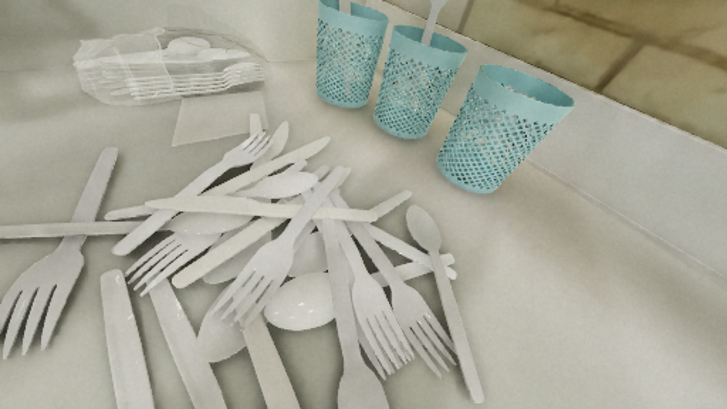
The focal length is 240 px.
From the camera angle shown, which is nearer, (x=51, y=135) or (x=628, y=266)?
(x=51, y=135)

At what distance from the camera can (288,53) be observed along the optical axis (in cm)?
42.3

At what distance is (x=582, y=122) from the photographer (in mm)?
303

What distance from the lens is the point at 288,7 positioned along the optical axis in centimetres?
37.8

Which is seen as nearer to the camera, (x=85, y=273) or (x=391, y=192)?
(x=85, y=273)

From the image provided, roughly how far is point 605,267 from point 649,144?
0.523 ft

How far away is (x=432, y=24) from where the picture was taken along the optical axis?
27.6cm

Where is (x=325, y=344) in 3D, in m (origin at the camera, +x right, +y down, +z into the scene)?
(-0.023, 0.084, 0.142)

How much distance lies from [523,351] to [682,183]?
29.4 centimetres

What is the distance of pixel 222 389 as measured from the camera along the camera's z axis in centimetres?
11.9

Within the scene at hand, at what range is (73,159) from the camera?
19.1cm

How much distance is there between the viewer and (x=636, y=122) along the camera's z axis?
0.889 feet

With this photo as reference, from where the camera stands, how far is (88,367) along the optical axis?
115 millimetres

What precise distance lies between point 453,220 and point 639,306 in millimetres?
180

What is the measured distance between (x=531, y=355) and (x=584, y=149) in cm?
29.1

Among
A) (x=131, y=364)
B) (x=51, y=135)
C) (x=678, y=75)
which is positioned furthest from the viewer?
(x=678, y=75)

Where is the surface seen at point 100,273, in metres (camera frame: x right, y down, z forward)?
(-0.159, 0.041, 0.142)
